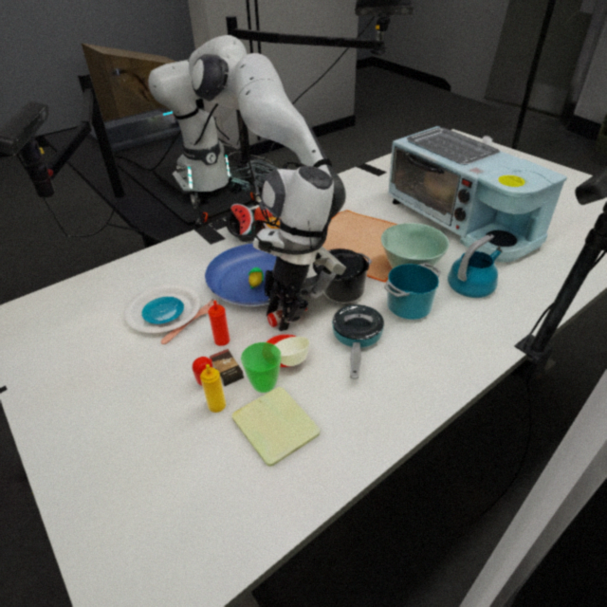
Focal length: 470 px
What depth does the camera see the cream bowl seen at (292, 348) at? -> Approximately 0.995 m
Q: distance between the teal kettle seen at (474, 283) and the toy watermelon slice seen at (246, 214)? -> Approximately 0.655 m
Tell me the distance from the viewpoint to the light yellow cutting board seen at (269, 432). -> Approximately 0.845 m
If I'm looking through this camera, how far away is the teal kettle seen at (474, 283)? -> Approximately 1.107 m
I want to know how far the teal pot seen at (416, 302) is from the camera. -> Approximately 1.034 m
